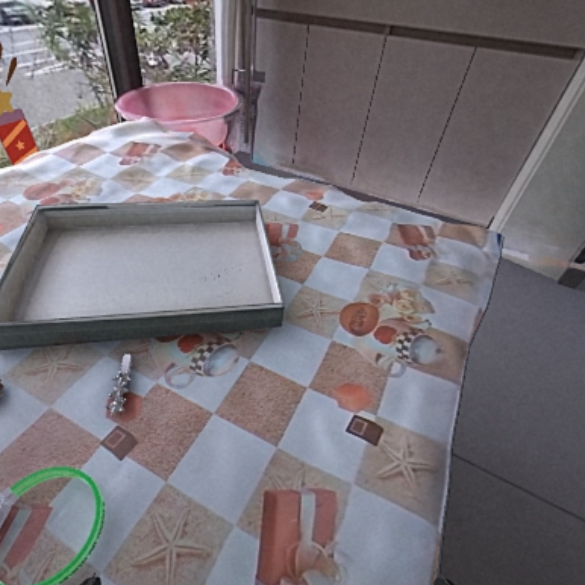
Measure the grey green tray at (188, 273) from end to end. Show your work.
Real size ≈ 31.5 cm
Opposite edges: (0, 279), (272, 256)
Size in the image = √((272 - 0)² + (279 - 256)²) = 273 px
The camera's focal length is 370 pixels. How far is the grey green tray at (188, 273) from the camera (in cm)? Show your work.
Depth = focal length · real size / size in the image = 370 · 31.5 / 273 = 42.7 cm
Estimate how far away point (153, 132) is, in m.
0.81
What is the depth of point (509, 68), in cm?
122.3
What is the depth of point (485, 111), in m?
1.32
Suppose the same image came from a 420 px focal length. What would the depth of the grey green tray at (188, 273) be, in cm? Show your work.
Depth = focal length · real size / size in the image = 420 · 31.5 / 273 = 48.5 cm
